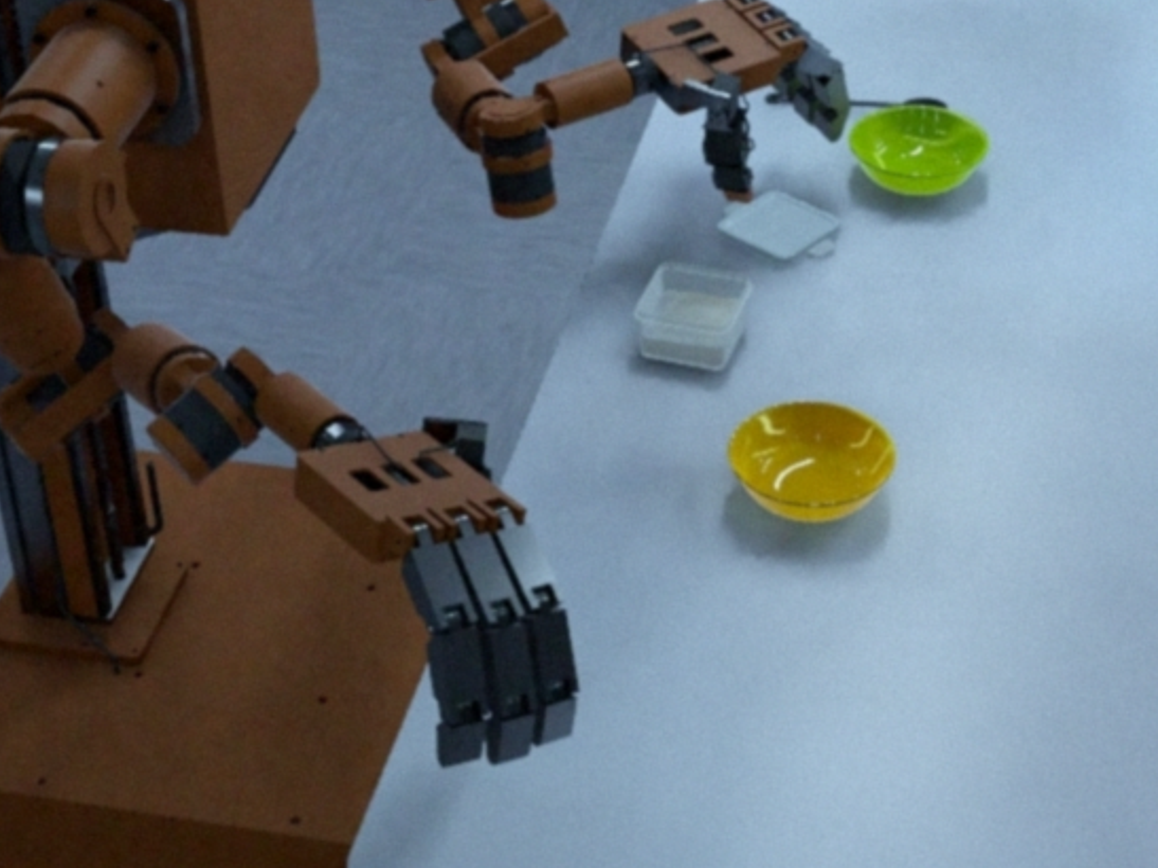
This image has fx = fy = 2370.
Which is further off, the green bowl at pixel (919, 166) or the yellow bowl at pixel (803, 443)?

The green bowl

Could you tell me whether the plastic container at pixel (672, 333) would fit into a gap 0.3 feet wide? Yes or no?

No

